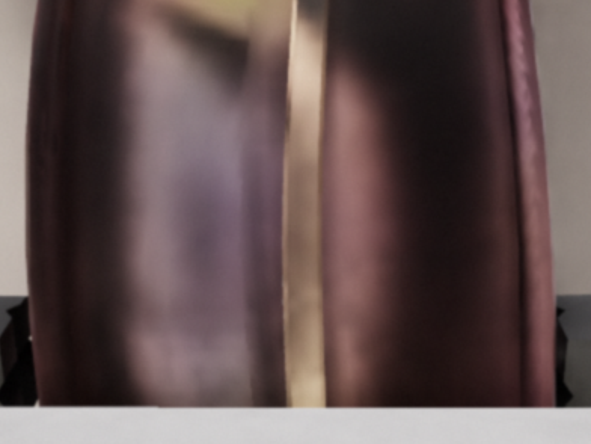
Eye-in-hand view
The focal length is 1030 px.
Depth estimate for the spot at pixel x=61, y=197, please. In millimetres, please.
135 mm.

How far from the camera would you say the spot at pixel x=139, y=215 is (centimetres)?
13.4 cm.

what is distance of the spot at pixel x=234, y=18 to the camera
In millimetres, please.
141 mm.

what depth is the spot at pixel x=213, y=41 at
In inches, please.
5.5 in.

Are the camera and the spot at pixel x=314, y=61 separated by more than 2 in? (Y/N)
Y.

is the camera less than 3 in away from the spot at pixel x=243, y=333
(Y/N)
N.

